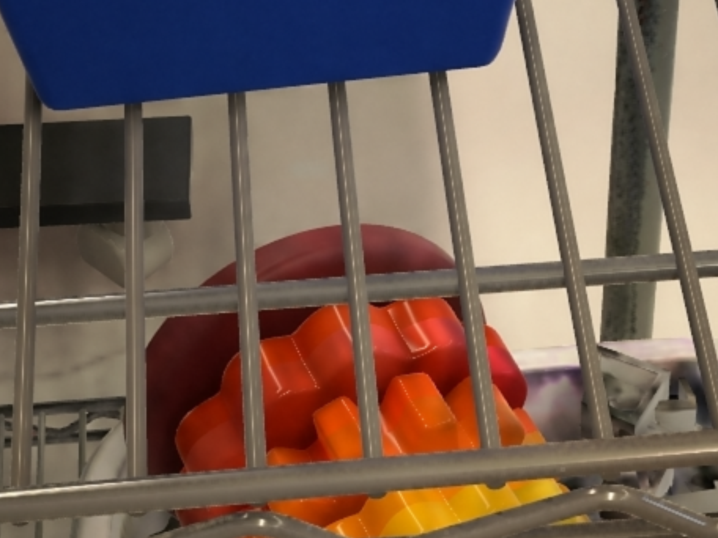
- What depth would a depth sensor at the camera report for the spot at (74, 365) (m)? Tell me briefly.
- I'd say 1.38 m.
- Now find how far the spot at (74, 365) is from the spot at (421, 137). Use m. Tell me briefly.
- ~0.27 m
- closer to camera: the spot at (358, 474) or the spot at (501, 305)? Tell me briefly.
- The spot at (358, 474), by the look of it.
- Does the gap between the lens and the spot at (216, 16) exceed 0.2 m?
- yes
